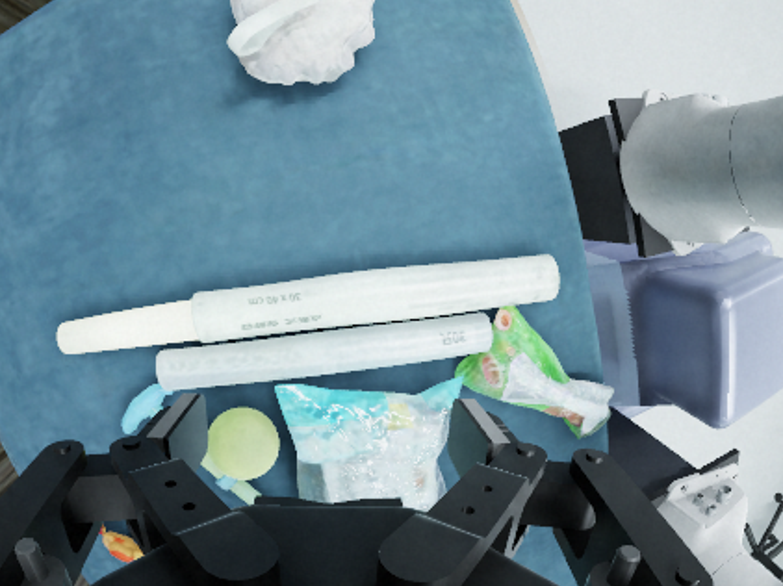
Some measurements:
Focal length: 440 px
Depth to the yellow green ball located at <245, 458>, please. In cm, please. Reply in plain English. -> Looks like 35.9cm.
Tell me how wide the long white roll located at <290, 310> is. In cm, please. Reply in plain English. -> I'd estimate 4.4cm.
